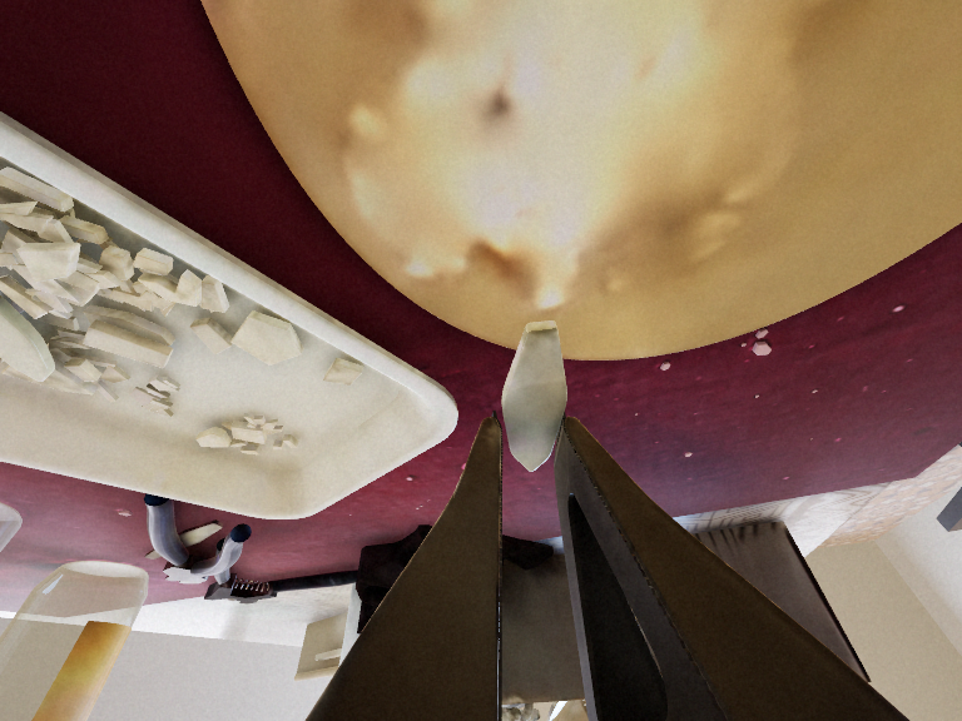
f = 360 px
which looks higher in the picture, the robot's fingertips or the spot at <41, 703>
The robot's fingertips.
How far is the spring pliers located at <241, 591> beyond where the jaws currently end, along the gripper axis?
86 mm.
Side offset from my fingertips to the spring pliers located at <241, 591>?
Left 258 mm.
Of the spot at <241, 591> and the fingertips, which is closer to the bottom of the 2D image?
The spot at <241, 591>.
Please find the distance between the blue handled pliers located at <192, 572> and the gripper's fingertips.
332 mm.
